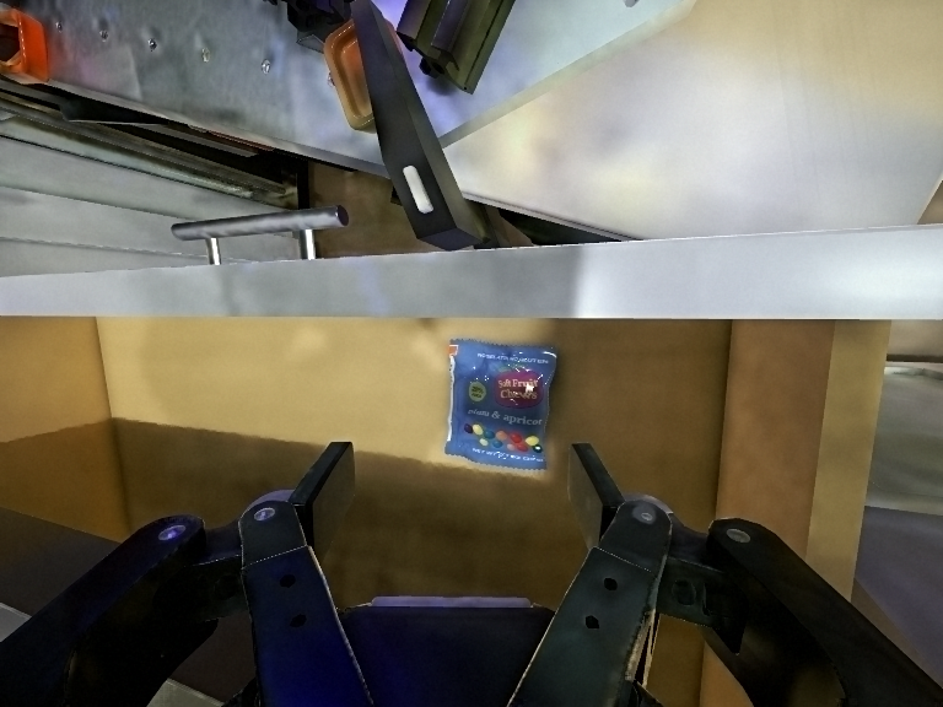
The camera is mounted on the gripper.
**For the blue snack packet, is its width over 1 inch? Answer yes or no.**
yes

